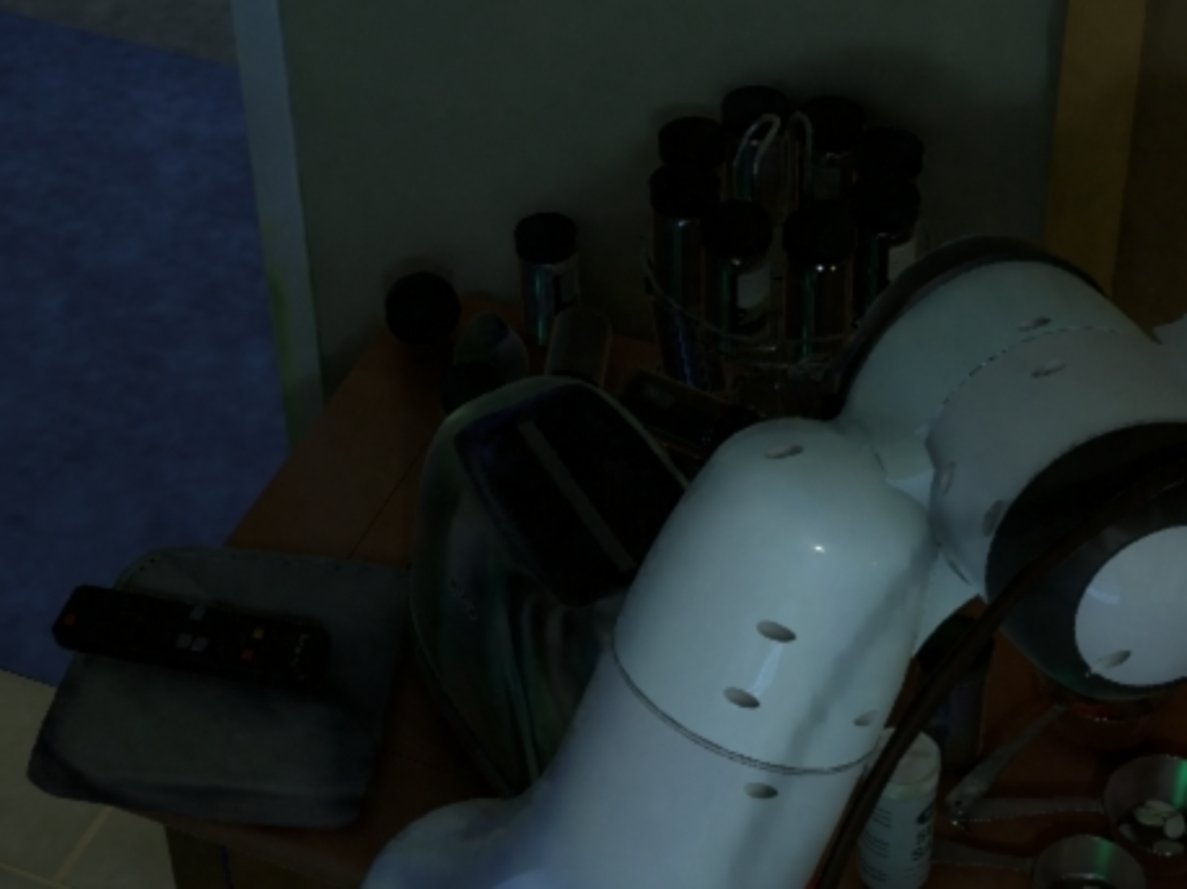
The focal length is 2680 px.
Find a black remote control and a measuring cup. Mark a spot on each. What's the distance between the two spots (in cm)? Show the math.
Black remote control: at (270, 641), depth: about 161.7 cm
Measuring cup: at (1170, 781), depth: about 151.8 cm
Difference in the image plane: about 52.2 cm
Depth difference = 161.7 - 151.8 = 9.9 cm
Distance = sqrt(difference in the image plane^2 + depth difference^2) = sqrt(52.2^2 + 9.9^2) = 53.1 cm
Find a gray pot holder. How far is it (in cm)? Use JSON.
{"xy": [198, 729], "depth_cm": 159.1}
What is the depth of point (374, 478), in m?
1.772
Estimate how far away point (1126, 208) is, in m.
1.541
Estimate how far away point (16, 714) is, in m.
2.780
